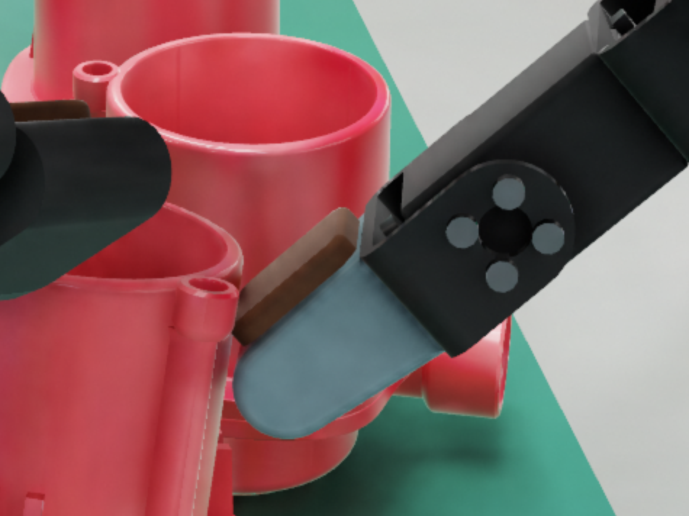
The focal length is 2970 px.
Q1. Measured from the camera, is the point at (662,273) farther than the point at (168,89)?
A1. yes

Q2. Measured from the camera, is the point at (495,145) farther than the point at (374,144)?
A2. no

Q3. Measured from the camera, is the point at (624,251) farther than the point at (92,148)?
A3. yes

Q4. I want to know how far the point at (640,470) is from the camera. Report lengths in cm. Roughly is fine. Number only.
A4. 191

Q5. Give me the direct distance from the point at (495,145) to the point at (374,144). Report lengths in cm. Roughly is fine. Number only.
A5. 11

